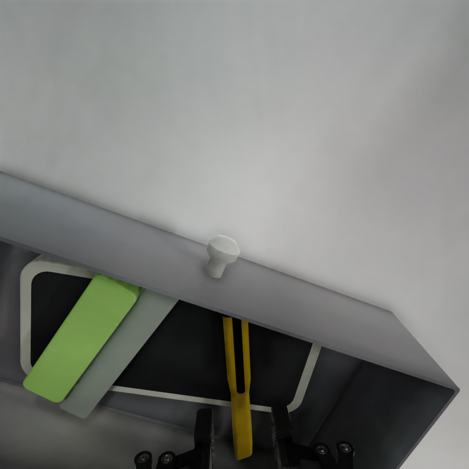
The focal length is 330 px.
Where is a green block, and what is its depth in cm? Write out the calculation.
Pixel: (78, 362)
Edges: (65, 319), (129, 362)
Apparent size = sqrt((129 - 65)**2 + (362 - 319)**2) = 77 px
Real size ~ 4.0 cm
Distance from the camera = focal length * real size / apparent size = 330 * 4.0 / 77 = 17.1 cm
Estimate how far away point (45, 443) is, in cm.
17.8
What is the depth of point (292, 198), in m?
0.169
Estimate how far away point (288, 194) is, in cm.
16.9
